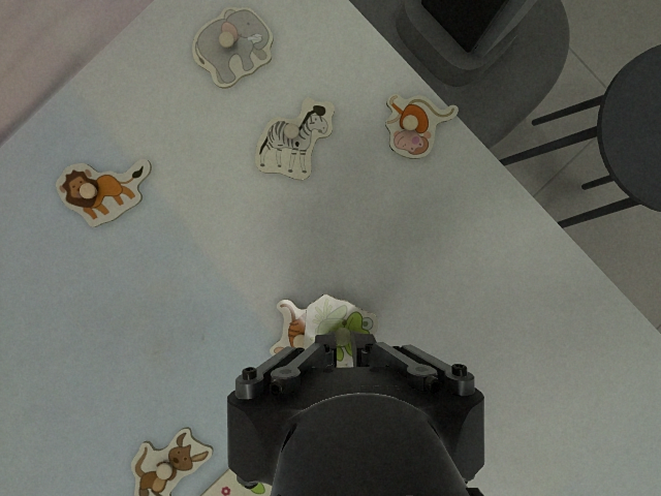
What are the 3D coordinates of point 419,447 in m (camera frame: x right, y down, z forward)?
(0.019, 0.043, 0.067)

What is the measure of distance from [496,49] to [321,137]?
64.0 centimetres

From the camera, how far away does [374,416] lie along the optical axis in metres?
0.075

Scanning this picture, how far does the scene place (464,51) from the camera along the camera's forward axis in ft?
2.203

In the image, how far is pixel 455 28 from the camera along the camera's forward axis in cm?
64.2

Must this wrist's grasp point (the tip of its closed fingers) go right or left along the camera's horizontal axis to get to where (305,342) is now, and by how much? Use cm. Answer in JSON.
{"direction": "left", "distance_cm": 2.7}

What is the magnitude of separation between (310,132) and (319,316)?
6.11 inches

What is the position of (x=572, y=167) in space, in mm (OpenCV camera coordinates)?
(797, -263, 1022)

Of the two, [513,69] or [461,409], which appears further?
[513,69]

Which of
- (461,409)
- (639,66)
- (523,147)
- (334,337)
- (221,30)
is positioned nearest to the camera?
(461,409)

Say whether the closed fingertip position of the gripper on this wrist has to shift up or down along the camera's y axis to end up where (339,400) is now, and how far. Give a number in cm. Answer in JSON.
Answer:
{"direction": "up", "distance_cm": 2.2}

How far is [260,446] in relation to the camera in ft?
0.318

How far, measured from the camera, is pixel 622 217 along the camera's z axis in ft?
3.362

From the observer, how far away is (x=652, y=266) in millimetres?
1027

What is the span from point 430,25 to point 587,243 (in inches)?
33.84

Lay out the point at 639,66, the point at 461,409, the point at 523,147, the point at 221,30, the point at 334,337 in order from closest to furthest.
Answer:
1. the point at 461,409
2. the point at 334,337
3. the point at 221,30
4. the point at 639,66
5. the point at 523,147

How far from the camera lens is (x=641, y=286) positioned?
1.026 m

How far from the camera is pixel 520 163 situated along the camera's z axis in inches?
40.13

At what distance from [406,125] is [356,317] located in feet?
0.537

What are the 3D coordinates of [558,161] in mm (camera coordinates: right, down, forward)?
(749, -284, 1021)

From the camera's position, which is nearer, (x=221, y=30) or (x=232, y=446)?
(x=232, y=446)

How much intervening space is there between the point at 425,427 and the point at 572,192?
124.0 centimetres

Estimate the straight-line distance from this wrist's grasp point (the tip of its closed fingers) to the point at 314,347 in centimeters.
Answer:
8.7

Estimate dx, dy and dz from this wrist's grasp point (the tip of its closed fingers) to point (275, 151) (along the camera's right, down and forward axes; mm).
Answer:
(-56, -147, 38)

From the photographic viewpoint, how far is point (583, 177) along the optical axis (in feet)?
3.354

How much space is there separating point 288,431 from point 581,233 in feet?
4.136

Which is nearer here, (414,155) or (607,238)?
(414,155)
